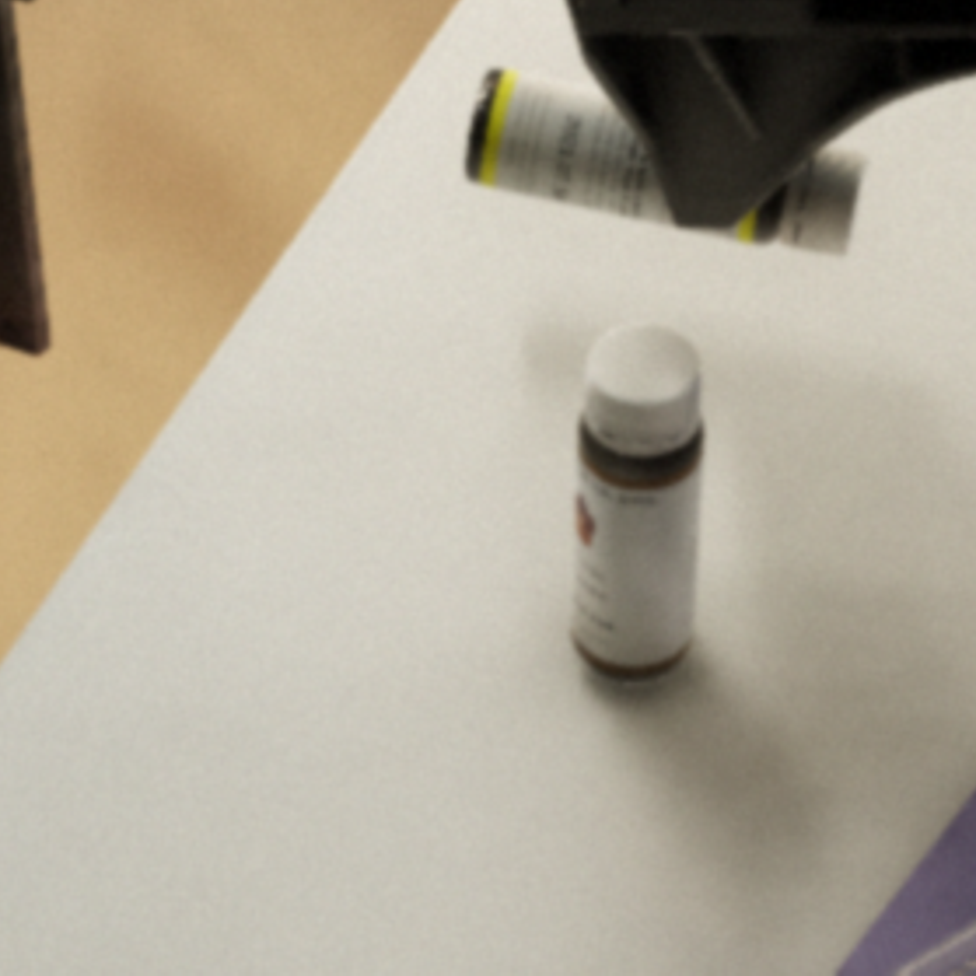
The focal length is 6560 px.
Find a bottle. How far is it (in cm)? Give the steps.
Position in the image: (645, 617)
Endpoints: (573, 544), (699, 551)
Apparent size = sqrt((699 - 573)^2 + (551 - 544)^2) = 126 px
True size ≈ 2.4 cm
Distance = focal length * true size / apparent size = 6560 * 2.4 / 126 = 125.0 cm
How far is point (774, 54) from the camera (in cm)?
124.8
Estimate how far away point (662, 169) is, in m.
1.279
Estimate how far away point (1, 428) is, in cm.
231.4
